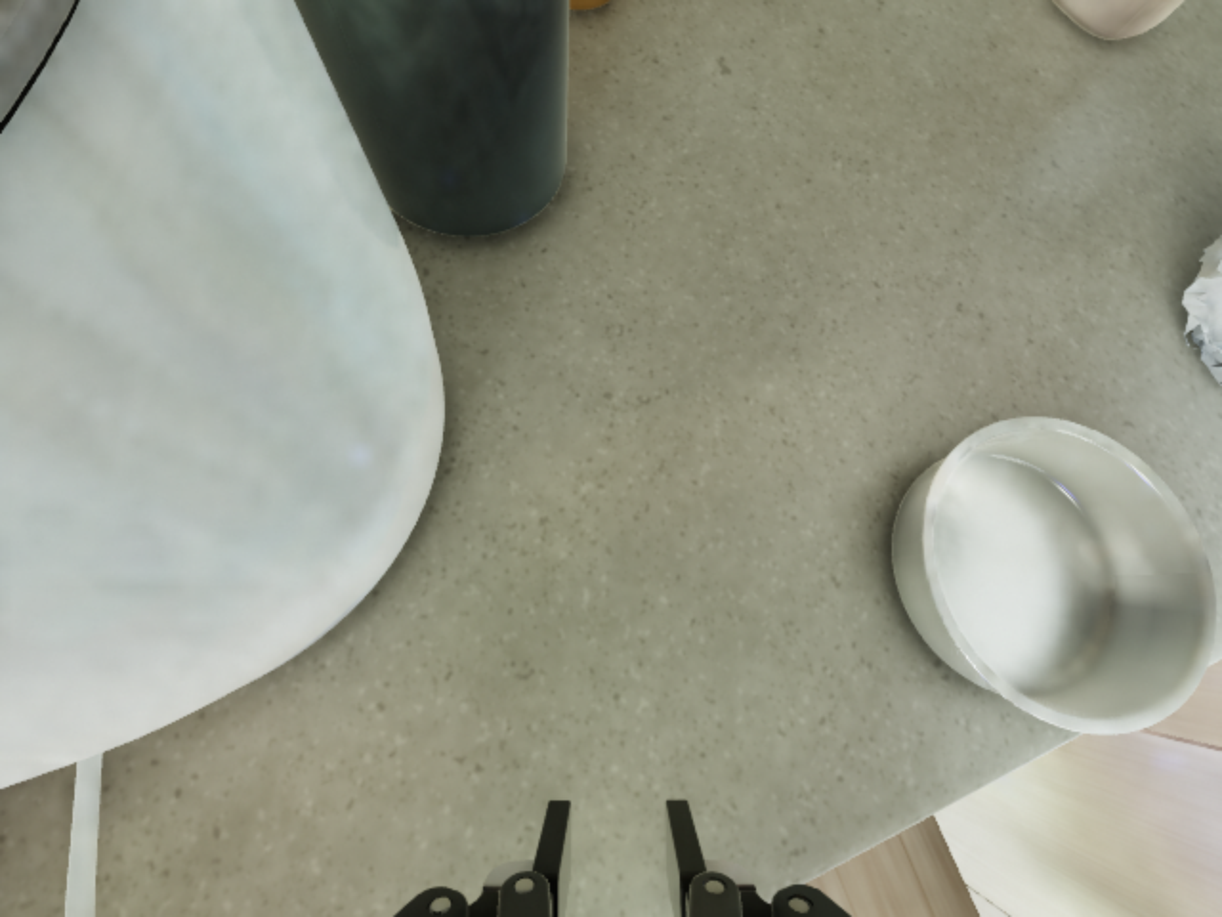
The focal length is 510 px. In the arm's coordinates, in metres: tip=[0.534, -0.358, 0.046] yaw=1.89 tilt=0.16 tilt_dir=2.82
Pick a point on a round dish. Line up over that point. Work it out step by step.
Round dish: pixel (1043, 549)
Spot straight below the gripper: (602, 769)
Offset right in the image ~ 0.232 m
Offset up in the image ~ 0.096 m
Image right, in the arm's axes = (cos(yaw), sin(yaw)) = (cos(1.89), sin(1.89)) = (-0.314, 0.949)
Image up, in the arm's axes = (-sin(yaw), cos(yaw)) = (-0.949, -0.314)
Move = offset right * image right + offset up * image up = 0.232 * (-0.314, 0.949) + 0.096 * (-0.949, -0.314) = (-0.164, 0.190) m
Goal = tip + move = (0.534, -0.358) + (-0.164, 0.190) = (0.370, -0.168) m
Distance to move = sqrt((-0.164)**2 + 0.190**2) = 0.251 m
Already lined up (within 0.02 m)? 0.251 >= 0.02, so no
